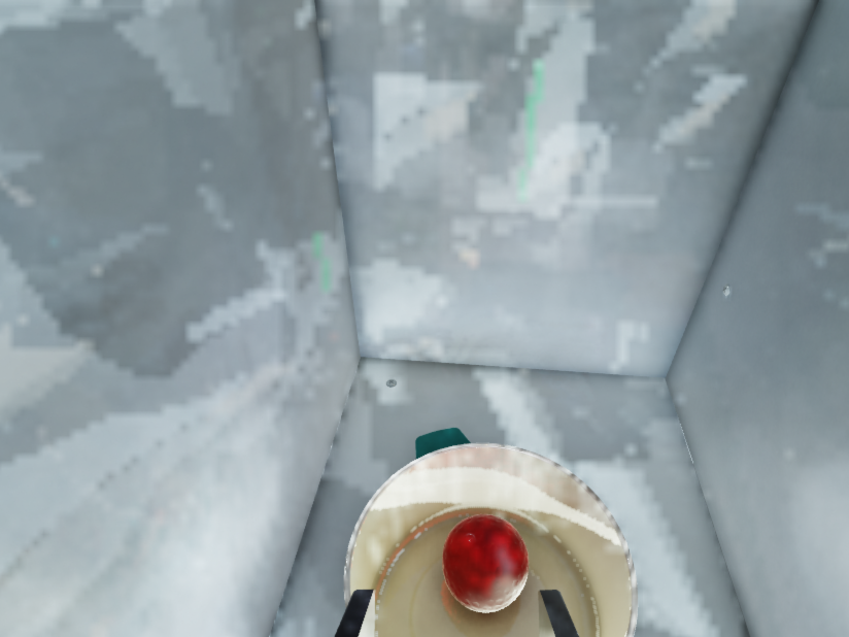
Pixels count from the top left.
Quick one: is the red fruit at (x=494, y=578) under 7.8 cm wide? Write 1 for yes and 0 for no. 1
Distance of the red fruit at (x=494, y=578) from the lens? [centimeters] 23.6
